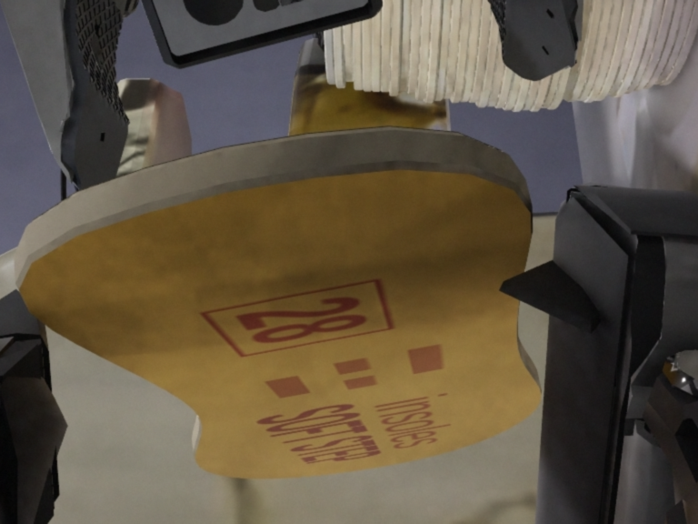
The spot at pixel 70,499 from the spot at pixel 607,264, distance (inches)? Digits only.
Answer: 11.4
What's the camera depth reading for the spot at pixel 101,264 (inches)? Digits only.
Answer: 4.0
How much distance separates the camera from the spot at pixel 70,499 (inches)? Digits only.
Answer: 13.6
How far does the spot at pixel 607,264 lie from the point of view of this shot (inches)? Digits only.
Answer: 3.7
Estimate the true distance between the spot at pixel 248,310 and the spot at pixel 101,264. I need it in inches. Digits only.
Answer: 1.0
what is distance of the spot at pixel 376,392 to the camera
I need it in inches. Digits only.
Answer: 7.1
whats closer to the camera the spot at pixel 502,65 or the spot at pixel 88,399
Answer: spot at pixel 88,399
